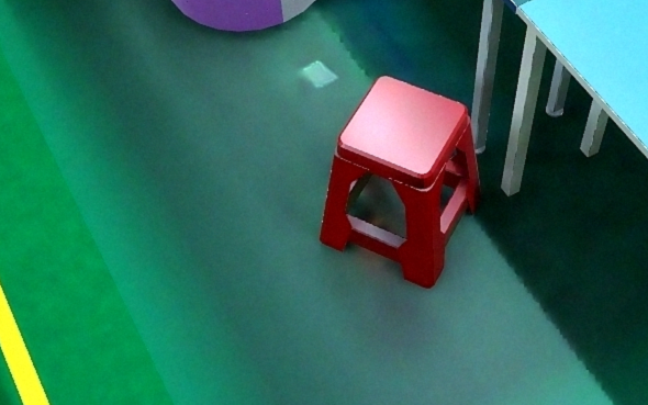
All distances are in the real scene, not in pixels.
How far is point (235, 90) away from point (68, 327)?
93.8 centimetres

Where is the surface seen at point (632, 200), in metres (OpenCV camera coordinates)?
(0.901, -0.006, 2.931)

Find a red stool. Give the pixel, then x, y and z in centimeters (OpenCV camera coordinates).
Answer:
[405, 134], at (20.8, -17.3, 255.6)

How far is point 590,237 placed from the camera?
286.8cm

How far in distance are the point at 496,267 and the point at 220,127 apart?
0.972 m

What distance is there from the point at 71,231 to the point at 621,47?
1637 mm

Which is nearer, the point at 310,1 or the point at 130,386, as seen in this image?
the point at 130,386

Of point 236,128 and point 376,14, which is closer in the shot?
point 236,128

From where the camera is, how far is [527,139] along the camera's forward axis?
9.050ft

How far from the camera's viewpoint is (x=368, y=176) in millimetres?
2940

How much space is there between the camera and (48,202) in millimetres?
3040

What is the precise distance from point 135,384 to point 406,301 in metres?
0.770

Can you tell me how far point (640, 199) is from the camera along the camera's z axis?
293.1cm

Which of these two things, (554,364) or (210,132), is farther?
(210,132)

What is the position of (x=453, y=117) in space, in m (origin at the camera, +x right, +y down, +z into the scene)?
(0.330, -0.216, 2.578)

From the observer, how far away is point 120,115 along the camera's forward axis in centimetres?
321.3

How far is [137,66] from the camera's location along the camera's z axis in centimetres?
332.6

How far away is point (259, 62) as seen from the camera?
130.25 inches
